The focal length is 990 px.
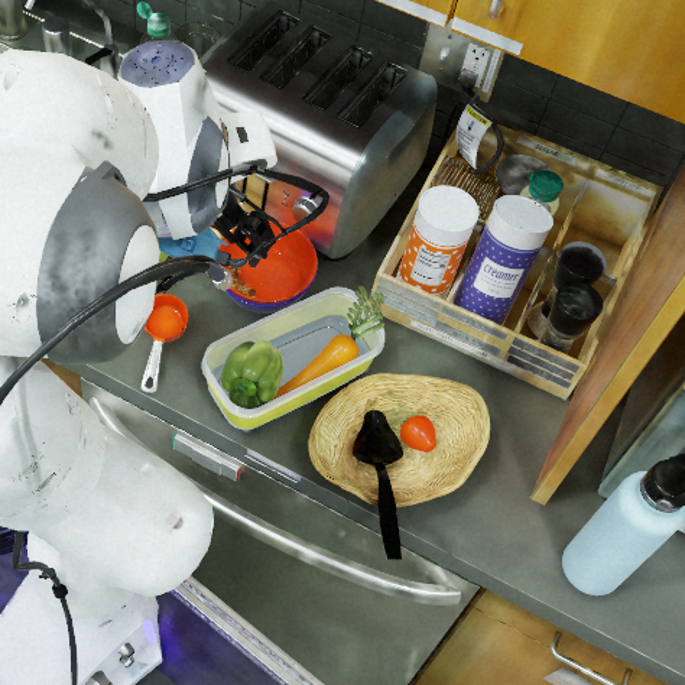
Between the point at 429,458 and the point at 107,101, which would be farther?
the point at 429,458

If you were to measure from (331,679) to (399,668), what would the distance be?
233mm

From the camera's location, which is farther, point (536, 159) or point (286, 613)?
point (286, 613)

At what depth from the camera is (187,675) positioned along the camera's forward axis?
3.591 ft

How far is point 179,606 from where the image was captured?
1.137m

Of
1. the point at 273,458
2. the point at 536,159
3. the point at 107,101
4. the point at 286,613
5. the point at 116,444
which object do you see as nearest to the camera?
the point at 107,101

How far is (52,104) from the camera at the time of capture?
0.574 metres

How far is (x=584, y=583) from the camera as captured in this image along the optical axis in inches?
47.12

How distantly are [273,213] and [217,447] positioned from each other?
34.4cm

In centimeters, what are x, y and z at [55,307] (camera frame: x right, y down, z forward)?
(-15.0, -1.9, 51.1)

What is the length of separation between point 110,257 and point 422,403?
823 mm

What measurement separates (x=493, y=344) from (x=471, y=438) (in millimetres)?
151

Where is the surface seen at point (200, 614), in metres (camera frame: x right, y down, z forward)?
(-0.162, 0.311, 1.126)

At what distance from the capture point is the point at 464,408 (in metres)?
1.277

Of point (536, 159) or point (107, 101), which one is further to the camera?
point (536, 159)

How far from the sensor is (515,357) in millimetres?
1347

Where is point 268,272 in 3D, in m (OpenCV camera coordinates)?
(-0.106, -0.099, 1.405)

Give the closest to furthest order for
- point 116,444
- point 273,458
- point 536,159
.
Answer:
point 116,444 → point 273,458 → point 536,159

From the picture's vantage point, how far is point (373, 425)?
1289 millimetres

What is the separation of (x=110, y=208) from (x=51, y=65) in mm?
121

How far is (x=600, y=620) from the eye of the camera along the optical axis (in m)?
1.202

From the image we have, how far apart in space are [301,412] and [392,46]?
0.568 metres

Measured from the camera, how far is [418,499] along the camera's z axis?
1191 millimetres
